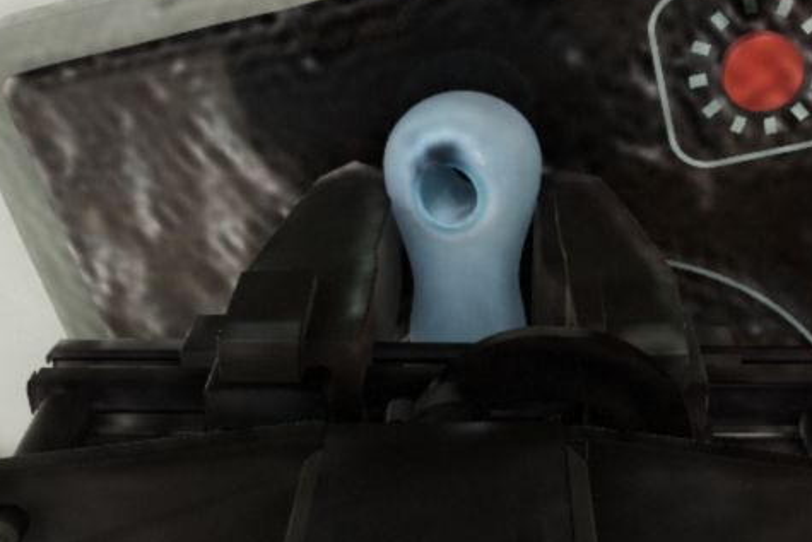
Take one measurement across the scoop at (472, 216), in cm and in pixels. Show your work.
Real size ≈ 2.0 cm
Endpoints: (395, 216), (531, 216)
Size in pixels = 531 - 395 = 136 px
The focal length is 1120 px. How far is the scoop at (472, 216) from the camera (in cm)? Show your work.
Depth = focal length · real size / size in pixels = 1120 · 2.0 / 136 = 16.5 cm
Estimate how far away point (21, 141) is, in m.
0.17
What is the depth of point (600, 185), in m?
0.16
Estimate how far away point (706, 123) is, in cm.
17.2
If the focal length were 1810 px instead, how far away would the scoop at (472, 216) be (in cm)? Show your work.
Depth = focal length · real size / size in pixels = 1810 · 2.0 / 136 = 26.6 cm
